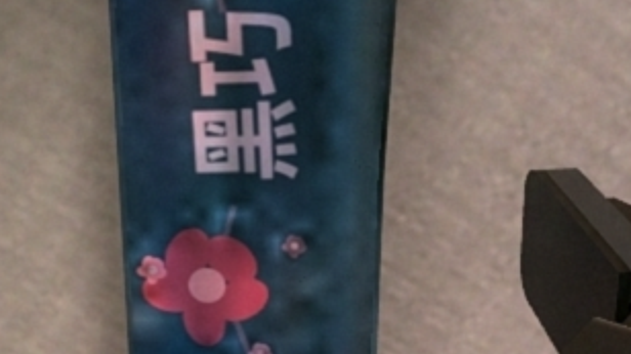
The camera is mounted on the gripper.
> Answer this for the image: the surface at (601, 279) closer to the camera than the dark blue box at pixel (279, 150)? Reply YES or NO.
YES
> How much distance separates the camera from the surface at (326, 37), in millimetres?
Approximately 178 millimetres
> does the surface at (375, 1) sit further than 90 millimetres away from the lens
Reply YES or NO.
YES
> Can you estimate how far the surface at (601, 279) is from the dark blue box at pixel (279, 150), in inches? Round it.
Approximately 3 inches
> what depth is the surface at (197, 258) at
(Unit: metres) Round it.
Approximately 0.19 metres
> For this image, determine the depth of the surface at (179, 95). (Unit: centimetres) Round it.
Approximately 18 centimetres
